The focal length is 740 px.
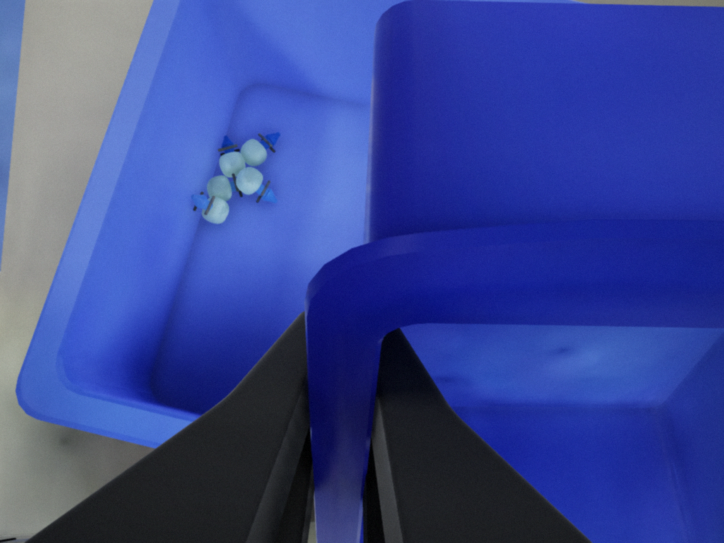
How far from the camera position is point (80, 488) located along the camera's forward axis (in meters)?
0.345

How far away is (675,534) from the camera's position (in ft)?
0.621

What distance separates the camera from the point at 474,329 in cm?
17.1

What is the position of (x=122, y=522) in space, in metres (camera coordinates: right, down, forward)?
(-0.018, 0.018, 0.055)

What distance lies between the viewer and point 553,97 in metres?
0.088

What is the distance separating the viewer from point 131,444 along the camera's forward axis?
35.1 centimetres

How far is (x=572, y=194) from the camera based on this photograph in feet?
0.254

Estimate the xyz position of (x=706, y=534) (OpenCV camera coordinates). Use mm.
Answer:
(84, 64, 182)

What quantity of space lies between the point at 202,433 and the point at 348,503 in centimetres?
4.5

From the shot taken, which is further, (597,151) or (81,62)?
(81,62)

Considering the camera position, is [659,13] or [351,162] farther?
[351,162]

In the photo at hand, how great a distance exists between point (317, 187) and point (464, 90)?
296 millimetres

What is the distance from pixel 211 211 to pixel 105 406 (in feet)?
0.434

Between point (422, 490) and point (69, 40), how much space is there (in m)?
0.412

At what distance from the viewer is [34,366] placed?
0.860 ft

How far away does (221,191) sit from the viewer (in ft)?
1.214

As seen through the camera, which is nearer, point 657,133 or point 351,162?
point 657,133
